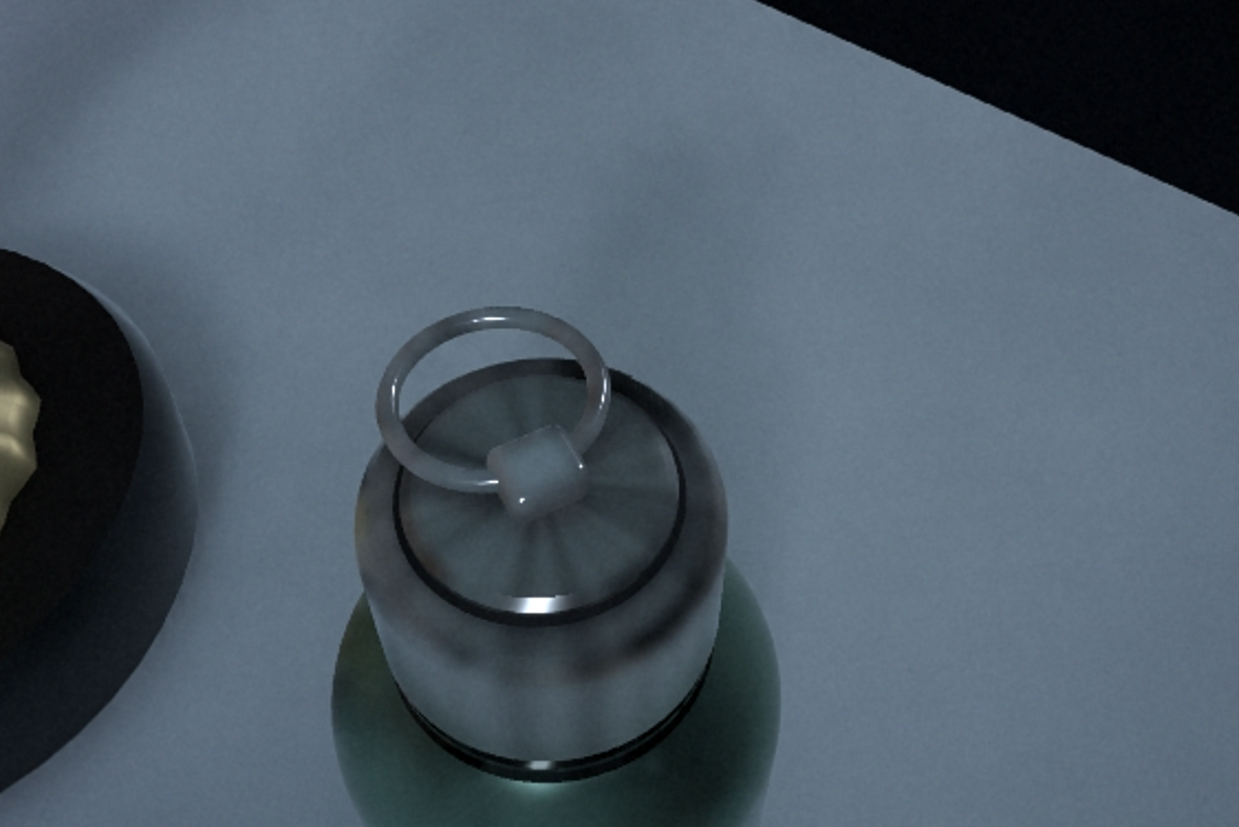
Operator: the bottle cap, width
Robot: 43 mm
